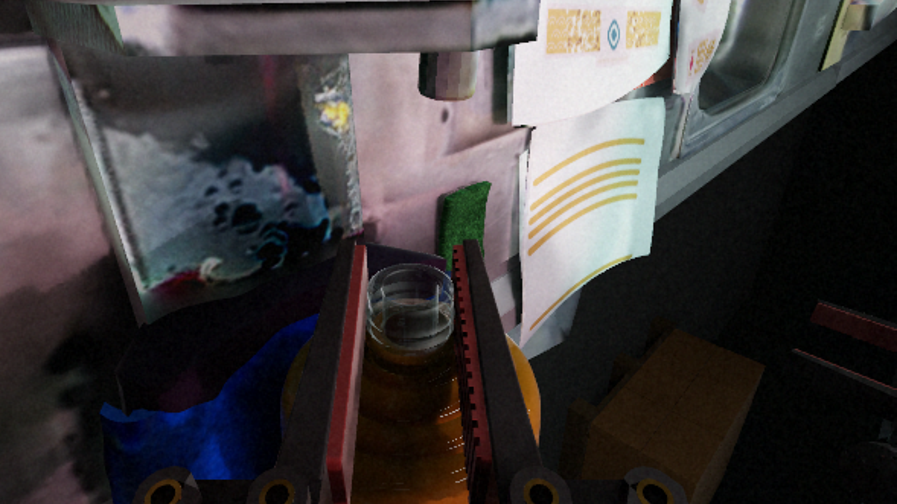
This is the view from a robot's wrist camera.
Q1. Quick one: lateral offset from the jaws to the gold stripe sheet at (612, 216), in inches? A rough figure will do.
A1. right by 7

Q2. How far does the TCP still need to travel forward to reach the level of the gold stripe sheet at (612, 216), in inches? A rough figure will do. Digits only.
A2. 11

